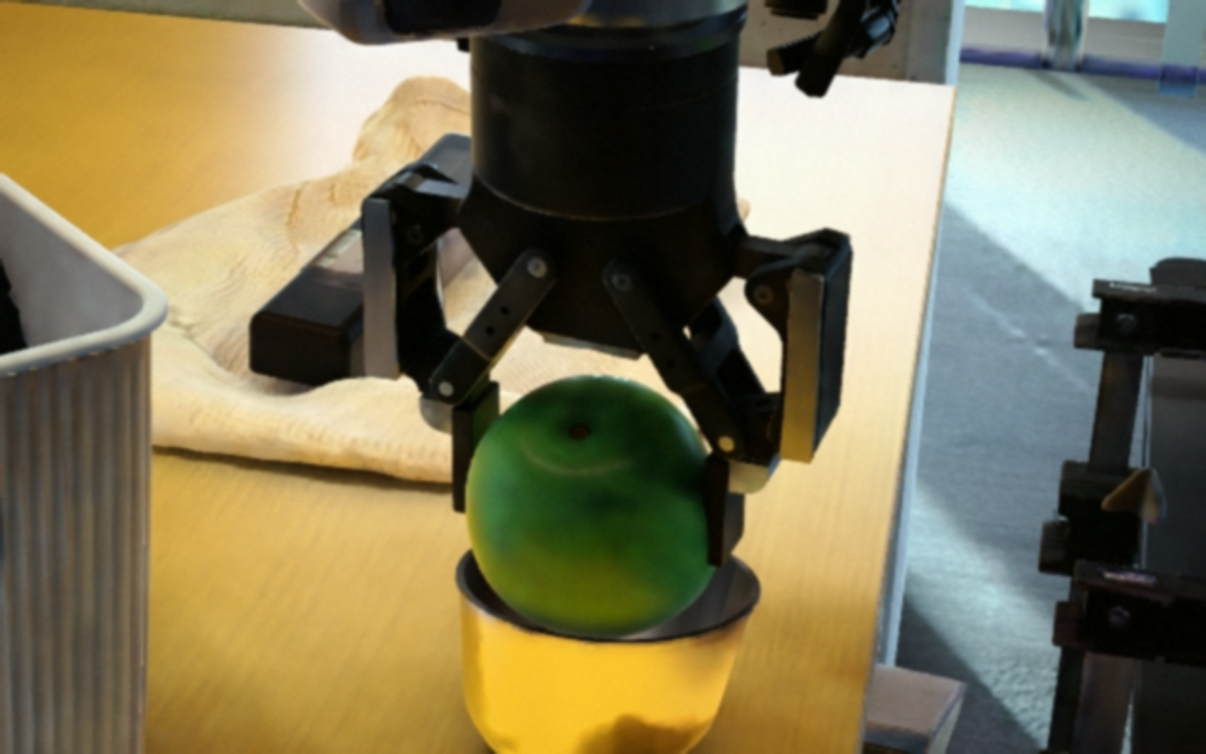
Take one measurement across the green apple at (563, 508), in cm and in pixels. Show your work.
Actual span ≈ 7.1 cm
Edge pixels: (465, 515), (702, 500)
Span in the image = √((702 - 465)² + (515 - 500)²) = 237 px
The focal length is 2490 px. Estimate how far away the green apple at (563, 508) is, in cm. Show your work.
Distance = focal length · actual span / span in the image = 2490 · 7.1 / 237 = 74.6 cm
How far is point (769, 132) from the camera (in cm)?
133.9
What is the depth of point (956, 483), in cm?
259.6
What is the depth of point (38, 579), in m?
0.692
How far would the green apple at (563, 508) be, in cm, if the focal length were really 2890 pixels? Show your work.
Distance = focal length · actual span / span in the image = 2890 · 7.1 / 237 = 86.6 cm
